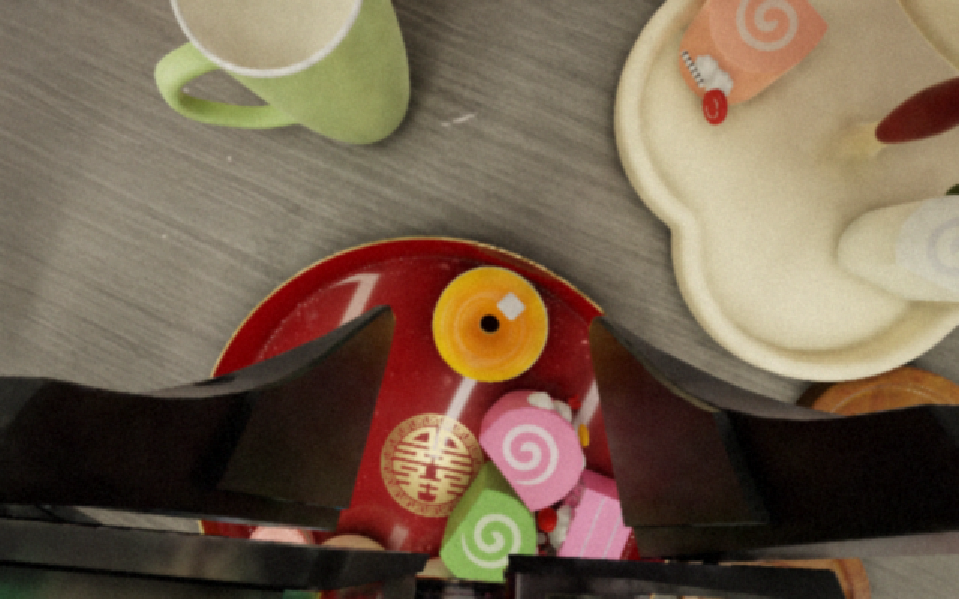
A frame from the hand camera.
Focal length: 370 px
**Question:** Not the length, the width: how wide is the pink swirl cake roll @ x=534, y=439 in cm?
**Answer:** 5.2 cm.

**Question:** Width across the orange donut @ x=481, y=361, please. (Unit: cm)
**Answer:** 6.5 cm.

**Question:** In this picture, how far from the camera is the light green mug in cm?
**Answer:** 16.2 cm.

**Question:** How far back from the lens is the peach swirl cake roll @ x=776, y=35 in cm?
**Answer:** 18.9 cm.

